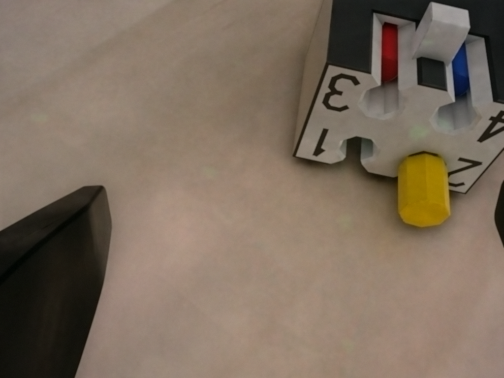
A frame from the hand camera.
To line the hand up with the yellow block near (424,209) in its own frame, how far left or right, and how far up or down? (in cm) Right by 3.7cm, then down by 2.0cm
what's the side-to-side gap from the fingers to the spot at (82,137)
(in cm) Left by 6.1cm
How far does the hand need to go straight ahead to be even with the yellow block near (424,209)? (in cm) 3.5cm
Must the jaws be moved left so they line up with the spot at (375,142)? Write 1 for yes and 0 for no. 0
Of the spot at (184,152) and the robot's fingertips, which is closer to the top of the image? The spot at (184,152)
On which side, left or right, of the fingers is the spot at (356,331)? Right
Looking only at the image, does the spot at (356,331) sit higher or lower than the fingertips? Lower
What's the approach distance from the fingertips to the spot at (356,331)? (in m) 0.014m
